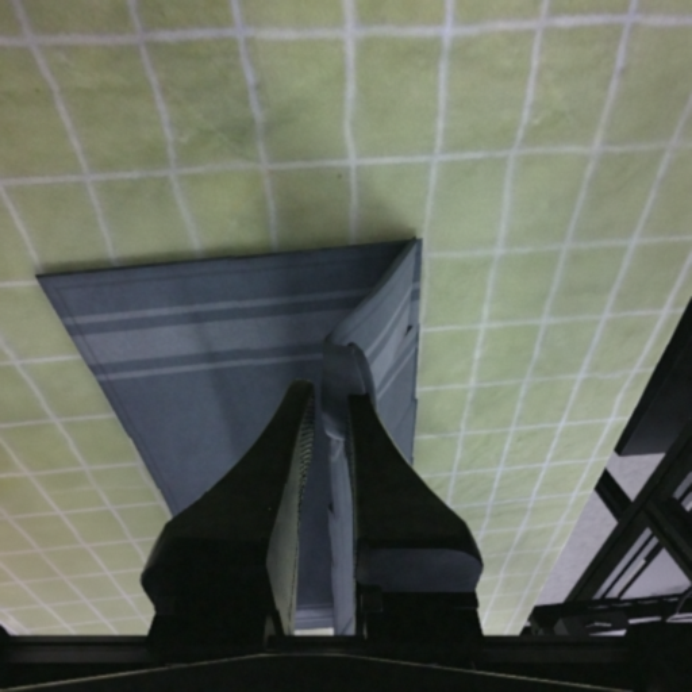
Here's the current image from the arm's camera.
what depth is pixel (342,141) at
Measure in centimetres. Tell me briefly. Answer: Around 17.4 cm.
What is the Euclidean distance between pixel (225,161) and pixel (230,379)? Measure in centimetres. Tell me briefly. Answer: approx 12.2 cm
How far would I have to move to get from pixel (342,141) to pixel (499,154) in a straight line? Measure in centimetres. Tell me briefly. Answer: Straight line: 7.5 cm.
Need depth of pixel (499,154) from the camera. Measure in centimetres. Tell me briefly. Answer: Somewhere near 18.3 cm.
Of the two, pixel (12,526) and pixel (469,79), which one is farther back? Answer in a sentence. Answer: Pixel (12,526) is further away.
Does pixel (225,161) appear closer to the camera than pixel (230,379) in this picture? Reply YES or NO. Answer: YES.
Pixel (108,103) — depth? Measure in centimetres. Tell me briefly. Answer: Estimated at 15.8 cm.
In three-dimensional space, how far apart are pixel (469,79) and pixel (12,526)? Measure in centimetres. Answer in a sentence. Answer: The distance is about 43.2 cm.
